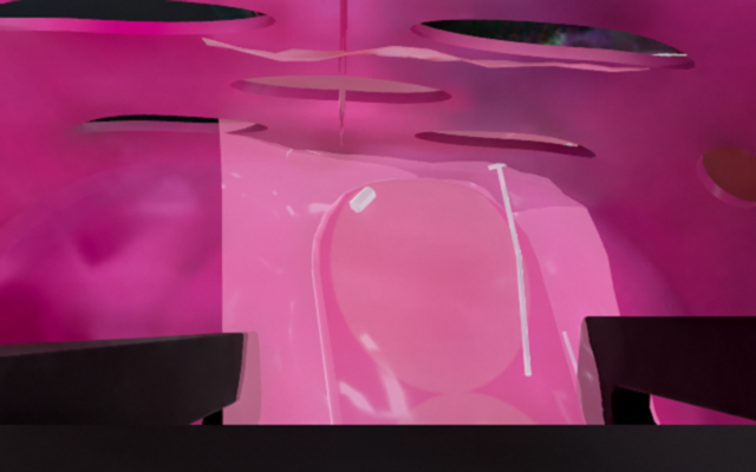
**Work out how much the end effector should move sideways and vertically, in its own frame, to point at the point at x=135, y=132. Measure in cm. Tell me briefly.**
You'd move 4.8cm left and 3.8cm up.

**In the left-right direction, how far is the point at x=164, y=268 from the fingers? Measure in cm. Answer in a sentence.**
The lateral offset of the point at x=164, y=268 from the gripper fingertips is 4.7cm left.

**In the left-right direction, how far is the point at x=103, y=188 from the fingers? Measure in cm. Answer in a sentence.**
The lateral offset of the point at x=103, y=188 from the gripper fingertips is 5.8cm left.

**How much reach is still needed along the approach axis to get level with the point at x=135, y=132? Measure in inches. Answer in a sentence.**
In the gripper's forward direction, the gap from the tips to the point at x=135, y=132 measures 0.3in.

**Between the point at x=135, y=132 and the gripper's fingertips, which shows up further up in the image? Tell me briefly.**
In the image, the point at x=135, y=132 appears further up.

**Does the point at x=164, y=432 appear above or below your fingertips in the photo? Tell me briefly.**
The point at x=164, y=432 appears below the fingertips in the photo.

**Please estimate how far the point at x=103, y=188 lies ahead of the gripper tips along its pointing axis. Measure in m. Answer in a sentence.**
In the pointing direction, the distance still to close between the jaws and the point at x=103, y=188 is 0.017m.

